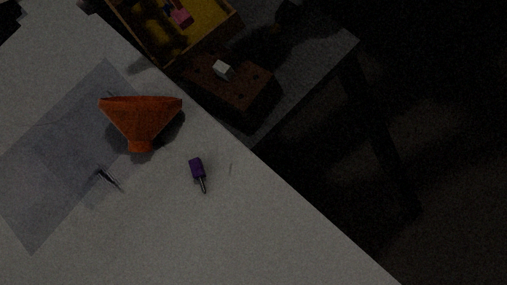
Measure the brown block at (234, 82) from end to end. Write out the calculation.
Actual span ≈ 14.2 cm
Opposite edges: (193, 58), (272, 105)
Span in pixels = √((272 − 193)² + (105 − 58)²) = 92 px
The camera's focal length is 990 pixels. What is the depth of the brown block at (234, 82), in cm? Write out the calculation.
Depth = focal length × actual span ÷ span in pixels = 990 × 14.2 ÷ 92 = 152.8 cm
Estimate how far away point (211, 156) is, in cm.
142.4
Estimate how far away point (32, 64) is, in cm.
161.4
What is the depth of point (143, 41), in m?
1.475
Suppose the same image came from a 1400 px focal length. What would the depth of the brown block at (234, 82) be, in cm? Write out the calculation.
Depth = focal length × actual span ÷ span in pixels = 1400 × 14.2 ÷ 92 = 216.1 cm
